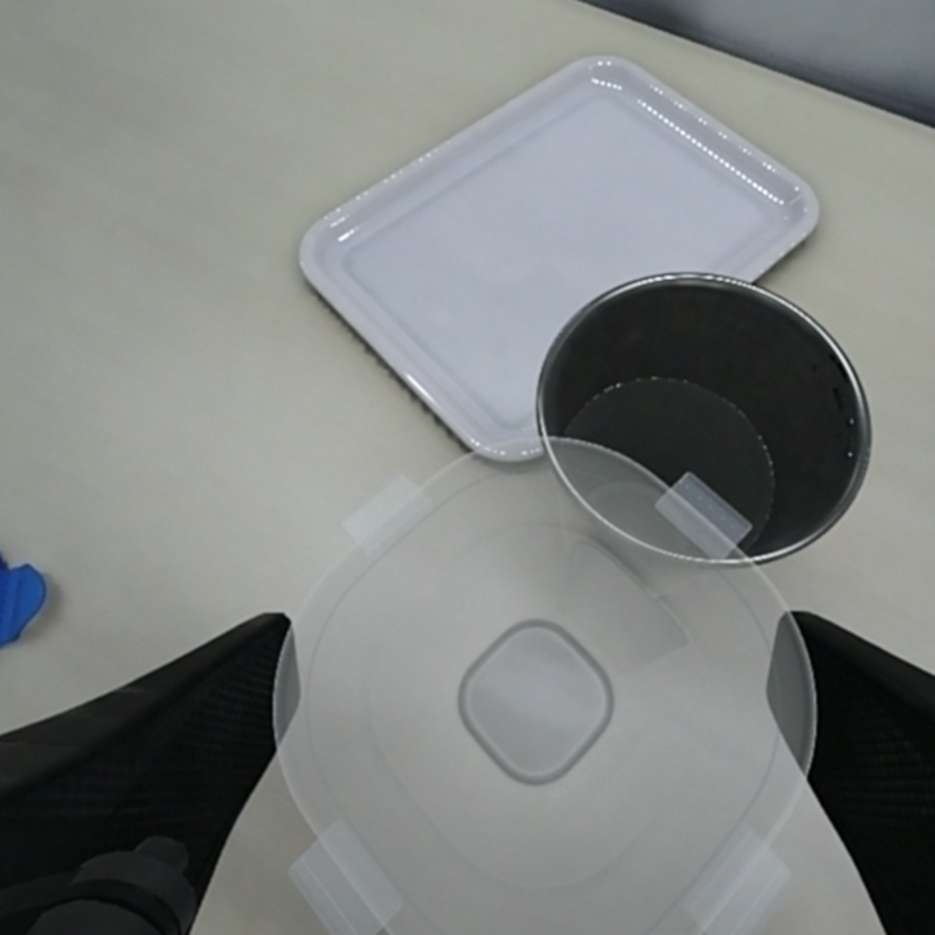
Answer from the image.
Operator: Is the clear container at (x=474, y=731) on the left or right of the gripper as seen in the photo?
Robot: left
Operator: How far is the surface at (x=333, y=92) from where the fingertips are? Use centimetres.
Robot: 41.6 centimetres
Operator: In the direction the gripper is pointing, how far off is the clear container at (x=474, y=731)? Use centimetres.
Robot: 8.9 centimetres
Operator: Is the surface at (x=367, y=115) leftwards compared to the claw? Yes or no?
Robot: yes
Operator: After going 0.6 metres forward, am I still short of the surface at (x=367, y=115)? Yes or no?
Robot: no
